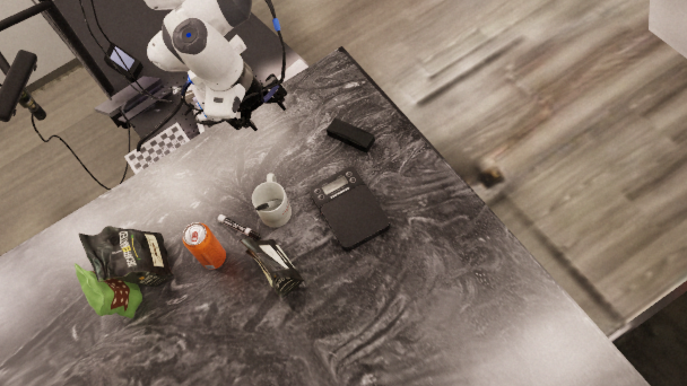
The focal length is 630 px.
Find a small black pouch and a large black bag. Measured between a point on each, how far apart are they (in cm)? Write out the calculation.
Small black pouch: at (268, 257), depth ≈ 137.7 cm
Large black bag: at (111, 255), depth ≈ 143.6 cm
Difference in the image plane ≈ 36.0 cm
Depth difference = 143.6 - 137.7 = 5.9 cm
Straight-line distance = sqrt(difference in the image plane^2 + depth difference^2) = sqrt(36.0^2 + 5.9^2) = 36.5 cm
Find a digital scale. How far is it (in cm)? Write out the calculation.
Pixel: (361, 208)
Edge pixels: (326, 222), (372, 194)
Size in pixels = sqrt((372 - 326)^2 + (222 - 194)^2) = 54 px
Physical size ≈ 13.0 cm
Depth = focal length * physical size / size in pixels = 630 * 13.0 / 54 = 151.7 cm
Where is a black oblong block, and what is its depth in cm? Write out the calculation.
Pixel: (364, 142)
Edge pixels: (329, 125), (372, 145)
Size in pixels = sqrt((372 - 329)^2 + (145 - 125)^2) = 47 px
Physical size ≈ 12.5 cm
Depth = focal length * physical size / size in pixels = 630 * 12.5 / 47 = 167.6 cm
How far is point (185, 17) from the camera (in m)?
1.17
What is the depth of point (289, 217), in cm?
155.3
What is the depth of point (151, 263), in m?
1.47
